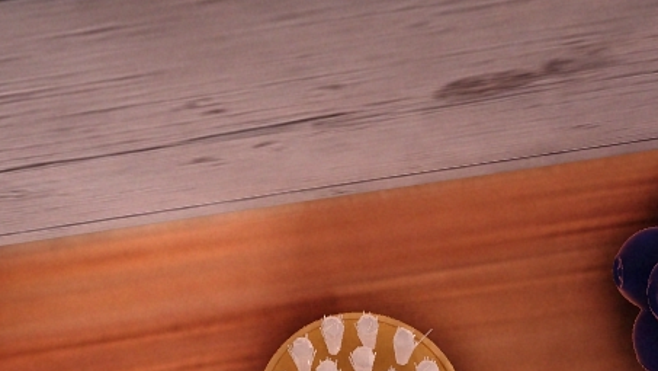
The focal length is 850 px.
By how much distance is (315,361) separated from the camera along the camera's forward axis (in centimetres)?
16.4

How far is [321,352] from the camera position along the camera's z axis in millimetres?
165

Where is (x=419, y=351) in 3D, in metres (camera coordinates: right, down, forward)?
(0.017, 0.032, 0.164)

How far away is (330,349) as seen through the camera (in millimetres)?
162

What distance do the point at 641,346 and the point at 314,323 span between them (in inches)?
2.52

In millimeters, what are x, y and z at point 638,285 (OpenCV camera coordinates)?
(60, 19, 164)

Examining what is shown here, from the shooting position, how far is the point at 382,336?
6.54 inches

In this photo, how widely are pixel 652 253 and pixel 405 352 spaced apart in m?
0.052

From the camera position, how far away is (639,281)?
16.4 cm

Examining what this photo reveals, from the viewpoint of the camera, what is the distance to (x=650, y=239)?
16.6 centimetres

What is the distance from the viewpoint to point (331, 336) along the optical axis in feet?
0.504

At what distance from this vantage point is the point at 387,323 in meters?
0.168

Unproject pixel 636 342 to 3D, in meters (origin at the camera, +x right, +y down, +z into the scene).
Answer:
(0.061, 0.031, 0.167)

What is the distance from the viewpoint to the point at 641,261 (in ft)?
0.538

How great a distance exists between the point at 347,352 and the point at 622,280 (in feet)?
0.186
